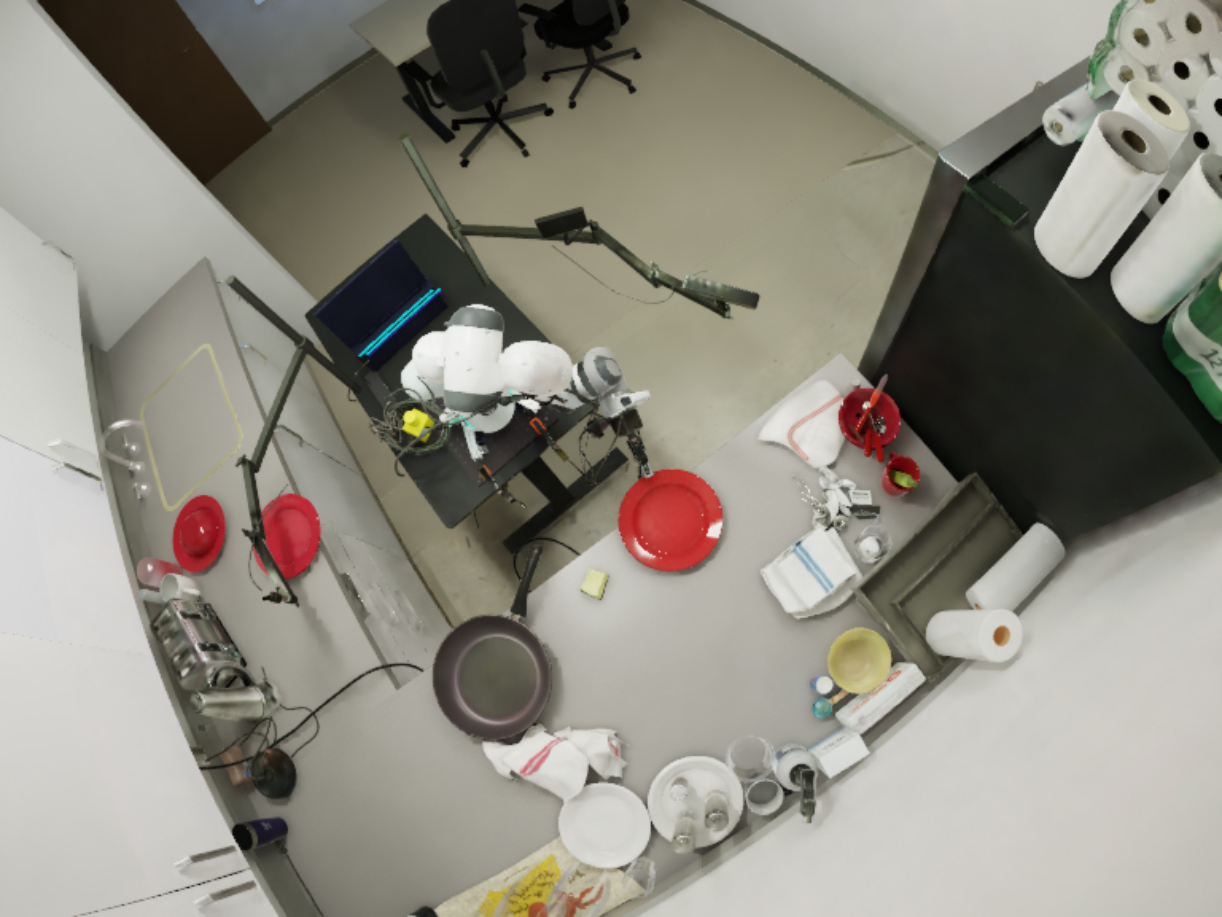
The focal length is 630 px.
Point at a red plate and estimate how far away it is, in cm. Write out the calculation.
Position in the image: (659, 529)
Edge pixels: (617, 520), (721, 520)
Apparent size = 721 - 617 = 104 px
Actual size: about 25.8 cm
Distance = focal length * actual size / apparent size = 630 * 25.8 / 104 = 156.3 cm
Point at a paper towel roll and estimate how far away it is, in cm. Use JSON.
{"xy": [1189, 212], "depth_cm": 55.6}
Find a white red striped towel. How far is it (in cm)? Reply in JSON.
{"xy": [799, 422], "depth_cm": 156.6}
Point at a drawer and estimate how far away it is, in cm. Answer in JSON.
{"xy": [400, 631], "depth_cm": 188.7}
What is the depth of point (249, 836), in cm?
127.1
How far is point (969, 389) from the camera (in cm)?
122.6
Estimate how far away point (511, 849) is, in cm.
135.5
